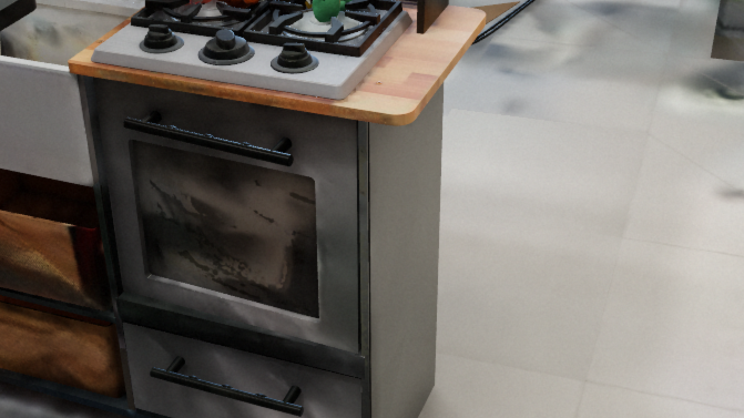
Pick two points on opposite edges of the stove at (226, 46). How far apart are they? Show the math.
Actual size: about 32.4 cm
Edges: (94, 49), (392, 44)
Apparent size = sqrt((392 - 94)^2 + (49 - 44)^2) = 298 px
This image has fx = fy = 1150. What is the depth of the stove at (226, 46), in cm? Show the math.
Distance from the camera = focal length * actual size / apparent size = 1150 * 32.4 / 298 = 125.0 cm
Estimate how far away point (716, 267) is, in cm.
188.7
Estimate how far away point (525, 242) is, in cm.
196.9
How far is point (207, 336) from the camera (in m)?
1.41
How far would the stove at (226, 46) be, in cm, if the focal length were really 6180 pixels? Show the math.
Distance from the camera = focal length * actual size / apparent size = 6180 * 32.4 / 298 = 671.9 cm
